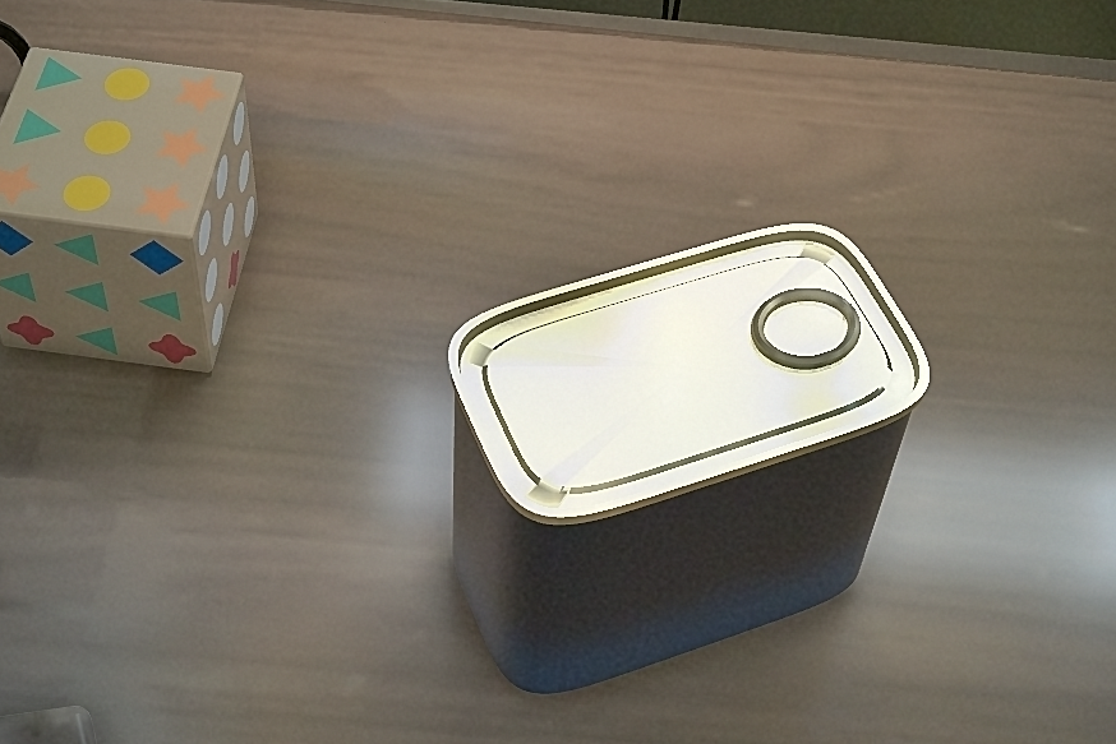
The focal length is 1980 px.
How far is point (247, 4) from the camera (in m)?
0.60
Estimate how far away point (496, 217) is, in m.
0.55
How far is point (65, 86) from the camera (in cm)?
50.1
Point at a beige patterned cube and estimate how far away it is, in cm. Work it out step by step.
Pixel: (134, 183)
Edges: (91, 357), (130, 58)
Span in pixels = √((130 − 91)² + (357 − 58)²) = 302 px
Real span ≈ 7.8 cm
Distance = focal length × real span / span in pixels = 1980 × 7.8 / 302 = 51.1 cm
